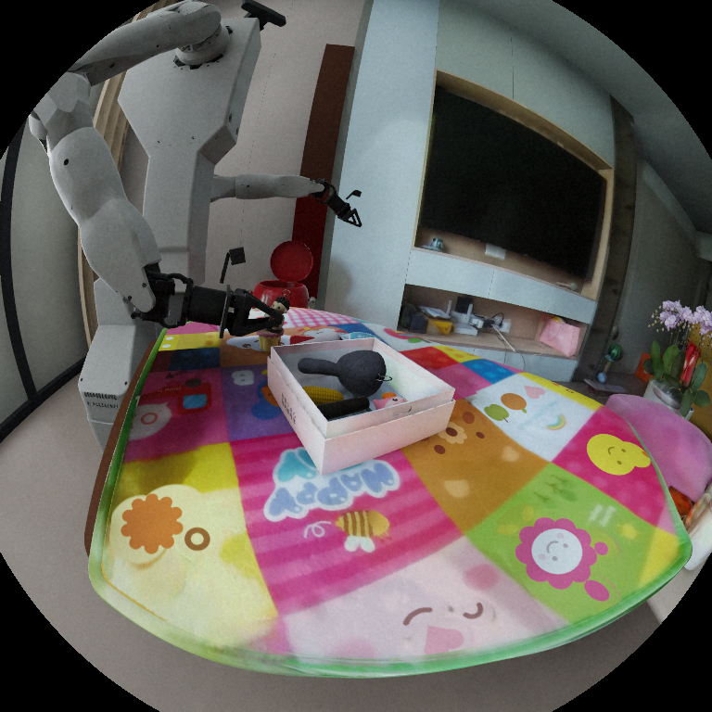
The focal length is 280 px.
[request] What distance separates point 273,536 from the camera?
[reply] About 0.208 meters
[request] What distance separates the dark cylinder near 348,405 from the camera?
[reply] About 0.336 meters
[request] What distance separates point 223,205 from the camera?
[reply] About 1.250 meters
